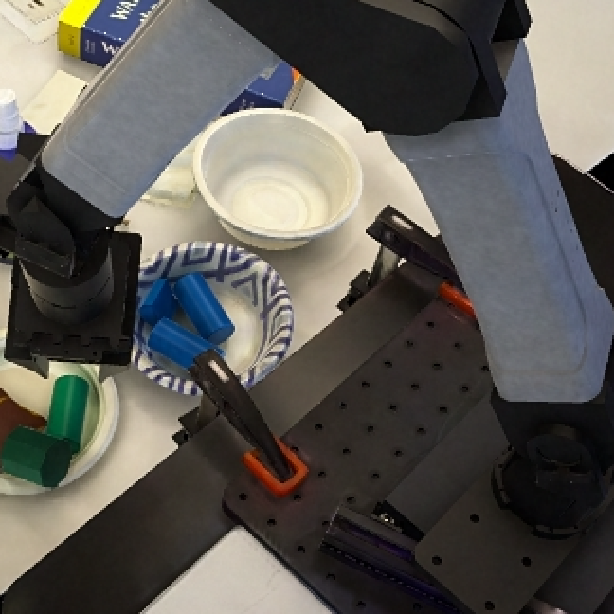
Q: Please give distance of the white bowl at pixel column 315, row 190 from the green eight sided block at pixel column 42, row 455. Answer in metres. Leave out the unit.
A: 0.395
Q: How far into the scene is point column 254, row 569, counting from the camera? Answer in metres. Leave out the unit.
A: 0.744
Q: What's the depth of the green eight sided block at pixel column 42, row 455 in this frame? Answer in metres. Leave out the unit.
A: 0.872
Q: Given point column 457, row 552 and the white bowl at pixel column 315, row 190, return the one closer to the camera.
A: point column 457, row 552
Q: please estimate depth for point column 357, row 440
Answer in metres. Leave out the unit.
A: 0.806
Q: Report the depth value at point column 342, row 198. Answer in metres. Leave out the unit.
A: 1.090
